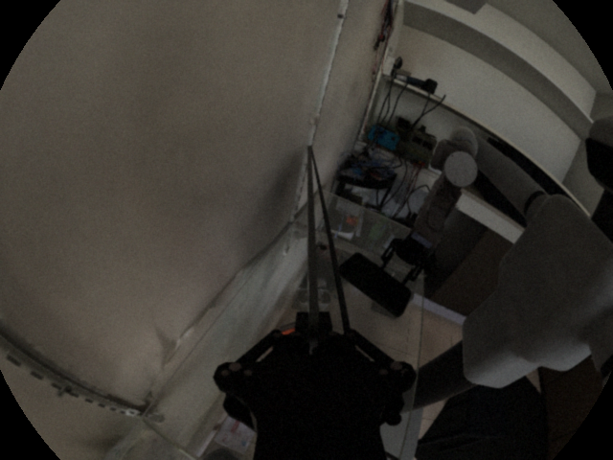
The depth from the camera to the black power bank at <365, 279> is forty-five centimetres.
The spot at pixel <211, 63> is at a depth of fourteen centimetres.
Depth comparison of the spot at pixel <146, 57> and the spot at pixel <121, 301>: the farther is the spot at pixel <121, 301>.
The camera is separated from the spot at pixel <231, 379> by eight centimetres.
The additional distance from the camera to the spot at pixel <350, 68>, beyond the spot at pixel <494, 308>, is fifteen centimetres.
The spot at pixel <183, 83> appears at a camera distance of thirteen centimetres.
